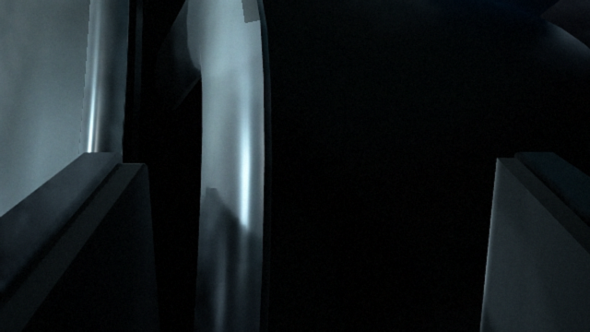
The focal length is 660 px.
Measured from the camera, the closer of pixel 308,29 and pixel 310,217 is pixel 310,217.
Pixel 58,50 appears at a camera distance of 4.1 inches.
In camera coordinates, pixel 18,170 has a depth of 3.9 inches.
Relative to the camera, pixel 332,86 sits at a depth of 5.5 inches.
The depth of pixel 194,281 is 4.3 inches.
